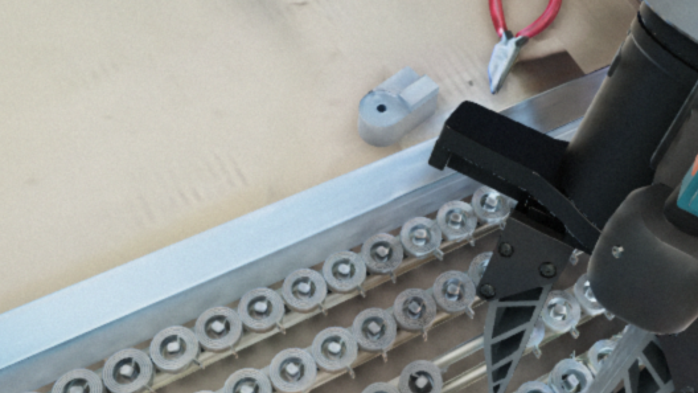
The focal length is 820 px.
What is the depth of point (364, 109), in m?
0.465
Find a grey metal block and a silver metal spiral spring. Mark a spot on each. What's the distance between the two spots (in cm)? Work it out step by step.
Grey metal block: pixel (393, 122), depth ~ 46.3 cm
Silver metal spiral spring: pixel (175, 352), depth ~ 37.7 cm
Difference across the image ~ 14.6 cm
Depth difference = 46.3 - 37.7 = 8.6 cm
Distance = sqrt(difference across the image**2 + depth difference**2) = sqrt(14.6**2 + 8.6**2) = 16.9 cm
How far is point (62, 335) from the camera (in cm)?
36.3
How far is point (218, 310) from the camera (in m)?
0.389
